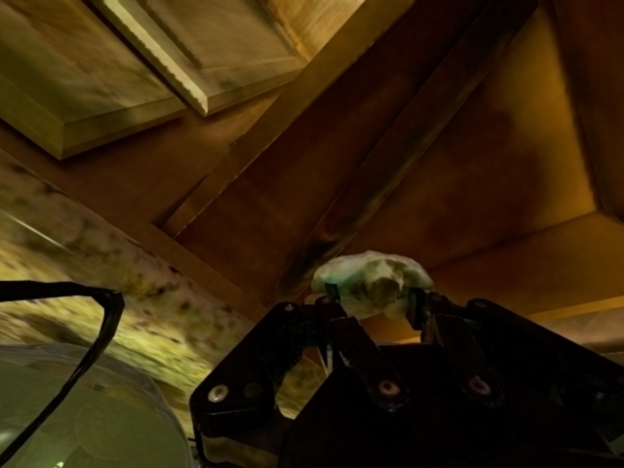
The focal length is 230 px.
- Of the garlic near (362, 278) and the surface at (23, 106), which sits deeper in the scene?
Options: the surface at (23, 106) | the garlic near (362, 278)
- the surface at (23, 106)
- Tell me how far into the scene the surface at (537, 273) sits, measured from the camera.
Options: 0.121 m | 0.333 m | 0.201 m
- 0.201 m
- Guess how far the surface at (482, 96) is from the lens.
Options: 0.172 m | 0.095 m
- 0.172 m
- Under 0.69 m from the camera, the surface at (175, 87)?
Options: No | Yes
- Yes
- Which has the lower depth value, the surface at (292, 59) or the surface at (497, 34)?
Options: the surface at (497, 34) | the surface at (292, 59)
- the surface at (497, 34)
